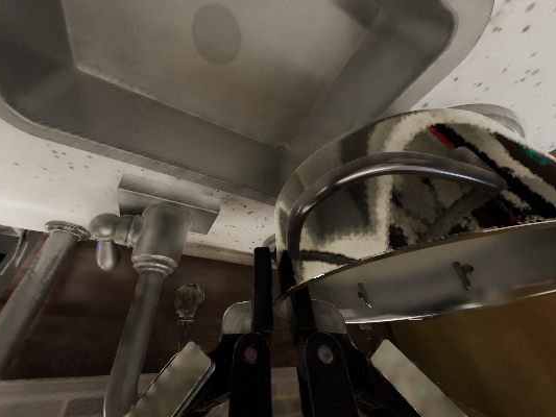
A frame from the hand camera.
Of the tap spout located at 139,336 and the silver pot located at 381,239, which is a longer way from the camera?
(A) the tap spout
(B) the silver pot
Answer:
(A) the tap spout
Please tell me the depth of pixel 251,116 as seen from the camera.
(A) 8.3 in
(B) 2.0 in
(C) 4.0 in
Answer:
(A) 8.3 in
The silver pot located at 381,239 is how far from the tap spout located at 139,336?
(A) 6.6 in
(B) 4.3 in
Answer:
(A) 6.6 in
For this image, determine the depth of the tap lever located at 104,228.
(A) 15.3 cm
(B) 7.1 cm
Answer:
(A) 15.3 cm
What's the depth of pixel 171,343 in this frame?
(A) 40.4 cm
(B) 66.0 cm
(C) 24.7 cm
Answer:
(C) 24.7 cm
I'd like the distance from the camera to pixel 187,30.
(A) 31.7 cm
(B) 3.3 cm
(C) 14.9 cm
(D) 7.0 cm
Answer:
(C) 14.9 cm
